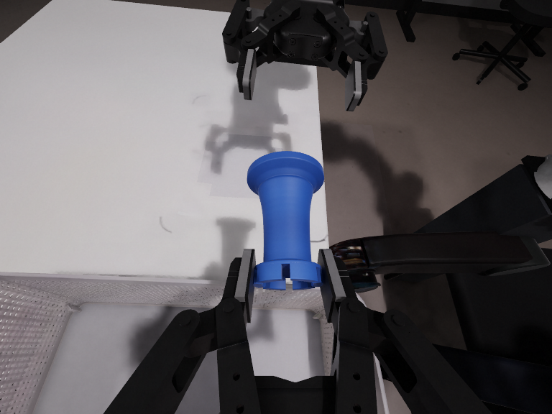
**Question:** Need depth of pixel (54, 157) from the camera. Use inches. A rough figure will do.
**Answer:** 16

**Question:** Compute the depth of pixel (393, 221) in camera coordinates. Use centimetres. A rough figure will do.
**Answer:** 125

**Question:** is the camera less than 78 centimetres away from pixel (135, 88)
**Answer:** yes

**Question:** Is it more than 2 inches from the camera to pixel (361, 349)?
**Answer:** yes

